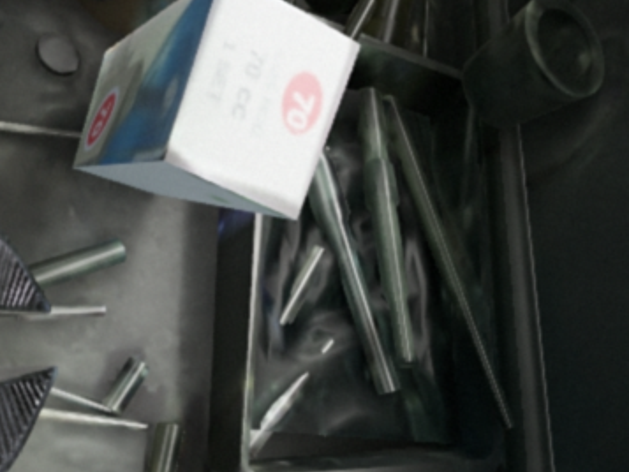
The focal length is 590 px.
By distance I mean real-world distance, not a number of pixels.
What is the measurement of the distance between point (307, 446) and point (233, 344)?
0.070 meters

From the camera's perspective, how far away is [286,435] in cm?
28.0

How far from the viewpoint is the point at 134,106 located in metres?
0.202

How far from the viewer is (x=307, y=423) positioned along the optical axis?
0.261m

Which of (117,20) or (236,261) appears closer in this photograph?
(236,261)

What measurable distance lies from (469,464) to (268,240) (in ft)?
0.462

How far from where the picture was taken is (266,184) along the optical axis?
0.555 ft

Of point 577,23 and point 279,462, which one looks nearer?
point 279,462

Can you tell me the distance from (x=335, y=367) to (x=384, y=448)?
0.217ft

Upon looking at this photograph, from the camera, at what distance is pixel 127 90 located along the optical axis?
219 millimetres

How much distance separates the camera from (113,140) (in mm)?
215

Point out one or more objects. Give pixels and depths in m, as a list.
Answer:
- dark hollow cylinder (517, 67): 0.318 m

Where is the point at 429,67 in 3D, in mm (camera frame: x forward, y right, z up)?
(342, 61, 91)

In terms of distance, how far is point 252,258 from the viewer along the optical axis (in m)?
0.254

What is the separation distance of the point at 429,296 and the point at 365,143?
8.9cm

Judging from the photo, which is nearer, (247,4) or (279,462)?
(247,4)

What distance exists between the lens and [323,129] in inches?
7.04

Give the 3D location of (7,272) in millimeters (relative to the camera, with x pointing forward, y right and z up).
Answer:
(154, -85, -10)
